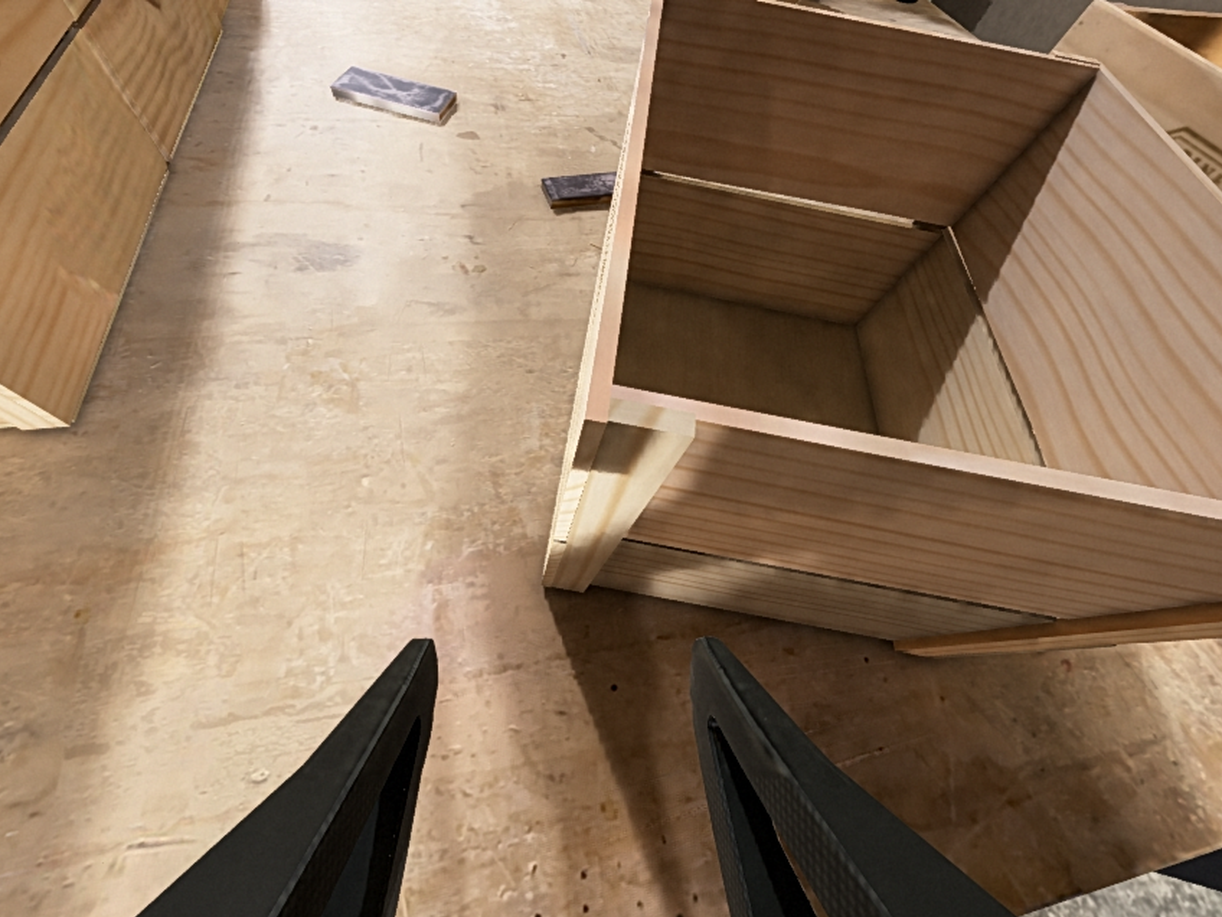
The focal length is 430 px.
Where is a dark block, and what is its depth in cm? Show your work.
Location: (397, 91)
Edge pixels: (336, 79), (451, 108)
Size in the image = √((451 − 336)² + (108 − 79)²) = 119 px
Actual size ≈ 16.0 cm
Depth = focal length × actual size ÷ size in the image = 430 × 16.0 ÷ 119 = 57.8 cm
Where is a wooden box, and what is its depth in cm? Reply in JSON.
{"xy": [899, 488], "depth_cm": 13.7}
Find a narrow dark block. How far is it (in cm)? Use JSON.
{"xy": [582, 191], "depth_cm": 53.1}
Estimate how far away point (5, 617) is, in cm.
28.2
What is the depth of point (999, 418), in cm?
30.1
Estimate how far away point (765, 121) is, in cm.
33.1
